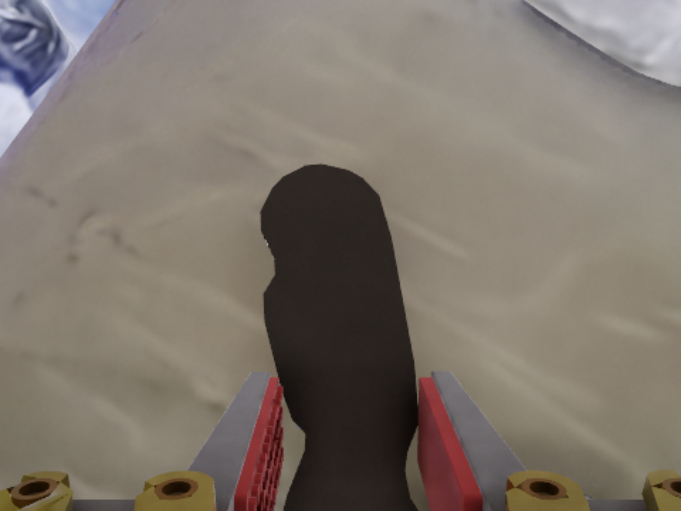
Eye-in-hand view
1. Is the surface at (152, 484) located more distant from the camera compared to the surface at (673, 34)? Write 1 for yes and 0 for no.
0
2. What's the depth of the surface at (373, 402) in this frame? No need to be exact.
about 16 cm
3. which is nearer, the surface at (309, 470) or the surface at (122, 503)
the surface at (122, 503)
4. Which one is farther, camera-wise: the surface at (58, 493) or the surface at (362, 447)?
the surface at (362, 447)
